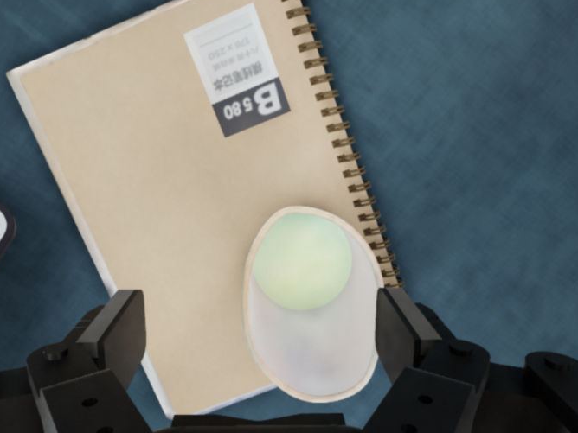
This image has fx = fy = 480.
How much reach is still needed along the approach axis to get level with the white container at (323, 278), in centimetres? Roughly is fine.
10 cm.
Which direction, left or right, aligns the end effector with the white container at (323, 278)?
Right.
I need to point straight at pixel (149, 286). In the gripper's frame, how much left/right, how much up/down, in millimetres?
62 mm left, 32 mm down.
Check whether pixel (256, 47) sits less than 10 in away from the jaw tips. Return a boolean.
True
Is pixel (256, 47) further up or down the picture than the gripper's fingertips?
Up.
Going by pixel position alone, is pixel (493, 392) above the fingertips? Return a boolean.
False.
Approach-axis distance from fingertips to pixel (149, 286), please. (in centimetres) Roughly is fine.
11 cm.
